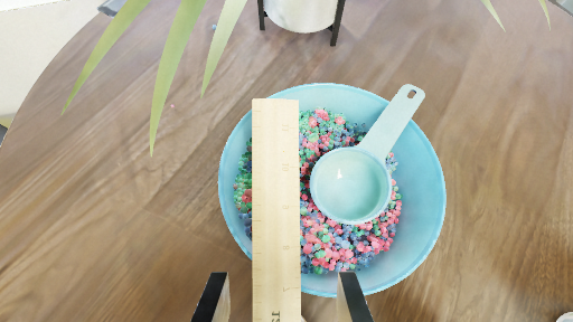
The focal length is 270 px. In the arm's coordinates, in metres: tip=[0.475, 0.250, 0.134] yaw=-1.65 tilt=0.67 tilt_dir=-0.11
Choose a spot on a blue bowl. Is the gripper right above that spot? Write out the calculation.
Blue bowl: at (417, 174)
Spot straight below the gripper: (282, 285)
Error right in the picture ~ 0.115 m
Error up in the picture ~ 0.084 m
Picture right, in the arm's axes = (cos(yaw), sin(yaw)) = (cos(-1.65), sin(-1.65)) = (-0.079, -0.997)
Picture up, in the arm's axes = (-sin(yaw), cos(yaw)) = (0.997, -0.079)
Move = error right * picture right + error up * picture up = 0.115 * (-0.079, -0.997) + 0.084 * (0.997, -0.079) = (0.075, -0.121) m
Target = tip + move = (0.475, 0.250) + (0.075, -0.121) = (0.550, 0.129) m
Length of the move = sqrt(0.075**2 + (-0.121)**2) = 0.142 m
Lined up (within 0.02 m)? 0.142 >= 0.02, so no
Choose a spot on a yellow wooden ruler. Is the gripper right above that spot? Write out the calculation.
Yellow wooden ruler: at (279, 264)
Spot straight below the gripper: (282, 285)
Error right in the picture ~ -0.002 m
Error up in the picture ~ 0.012 m
Picture right, in the arm's axes = (cos(yaw), sin(yaw)) = (cos(-1.65), sin(-1.65)) = (-0.079, -0.997)
Picture up, in the arm's axes = (-sin(yaw), cos(yaw)) = (0.997, -0.079)
Move = error right * picture right + error up * picture up = -0.002 * (-0.079, -0.997) + 0.012 * (0.997, -0.079) = (0.012, 0.001) m
Target = tip + move = (0.475, 0.250) + (0.012, 0.001) = (0.487, 0.251) m
Length of the move = sqrt(0.012**2 + 0.001**2) = 0.012 m
Lined up (within 0.02 m)? 0.012 < 0.02, so yes
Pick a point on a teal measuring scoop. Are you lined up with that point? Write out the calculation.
Teal measuring scoop: at (365, 193)
Spot straight below the gripper: (282, 285)
Error right in the picture ~ 0.071 m
Error up in the picture ~ 0.071 m
Picture right, in the arm's axes = (cos(yaw), sin(yaw)) = (cos(-1.65), sin(-1.65)) = (-0.079, -0.997)
Picture up, in the arm's axes = (-sin(yaw), cos(yaw)) = (0.997, -0.079)
Move = error right * picture right + error up * picture up = 0.071 * (-0.079, -0.997) + 0.071 * (0.997, -0.079) = (0.065, -0.076) m
Target = tip + move = (0.475, 0.250) + (0.065, -0.076) = (0.540, 0.174) m
Length of the move = sqrt(0.065**2 + (-0.076)**2) = 0.100 m
Lined up (within 0.02 m)? 0.100 >= 0.02, so no
